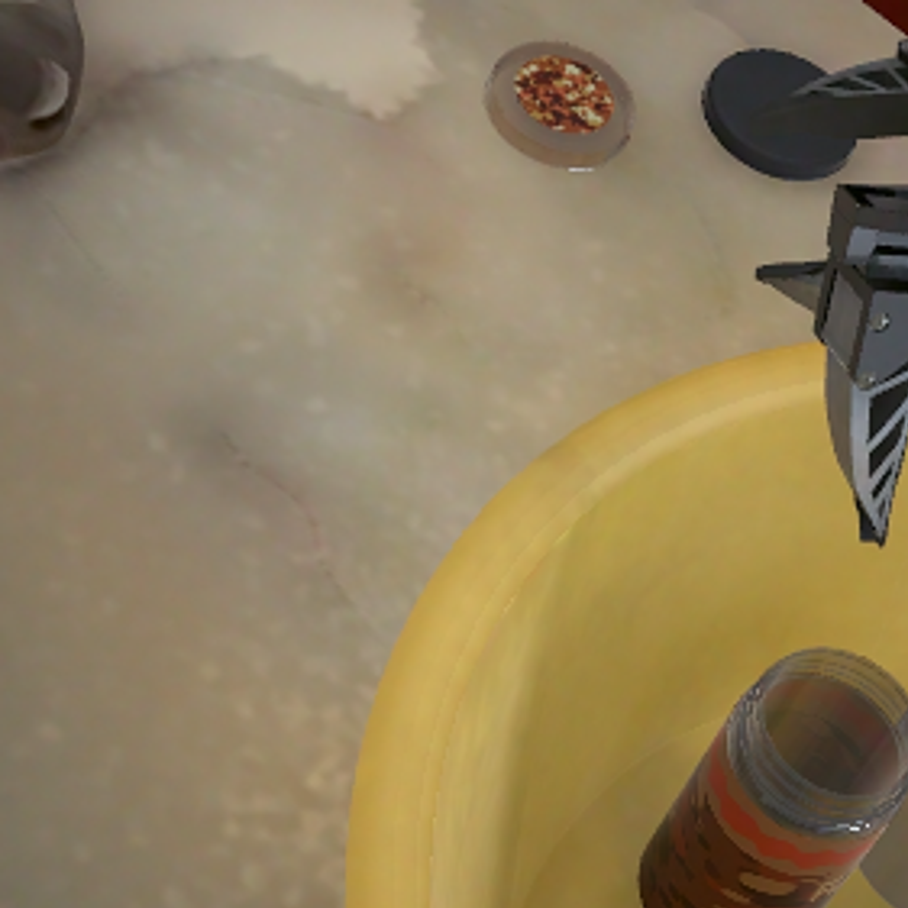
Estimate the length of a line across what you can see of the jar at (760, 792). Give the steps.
Real size ≈ 6.3 cm
Opposite edges: (703, 756), (862, 857)
Size in the image = √((862 − 703)² + (857 − 756)²) = 188 px
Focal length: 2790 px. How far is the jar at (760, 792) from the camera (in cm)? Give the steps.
Depth = focal length × real size ÷ size in the image = 2790 × 6.3 ÷ 188 = 93.5 cm
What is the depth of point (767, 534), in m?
1.002
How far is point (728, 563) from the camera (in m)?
0.998
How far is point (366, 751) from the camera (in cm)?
83.2
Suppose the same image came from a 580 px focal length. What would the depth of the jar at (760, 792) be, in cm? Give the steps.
Depth = focal length × real size ÷ size in the image = 580 × 6.3 ÷ 188 = 19.4 cm
